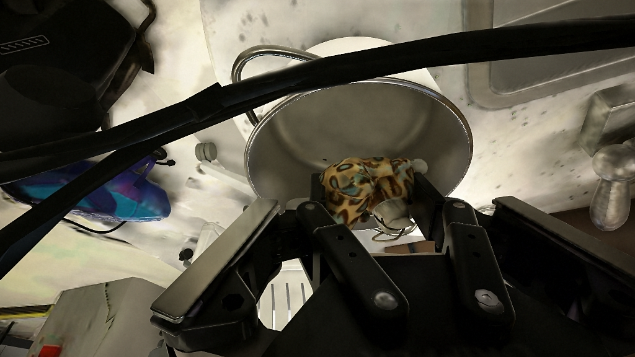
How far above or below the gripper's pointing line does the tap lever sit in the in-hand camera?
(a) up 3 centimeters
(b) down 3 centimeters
b
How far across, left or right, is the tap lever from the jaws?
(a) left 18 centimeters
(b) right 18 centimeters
b
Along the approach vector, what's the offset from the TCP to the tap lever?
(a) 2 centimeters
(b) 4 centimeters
a
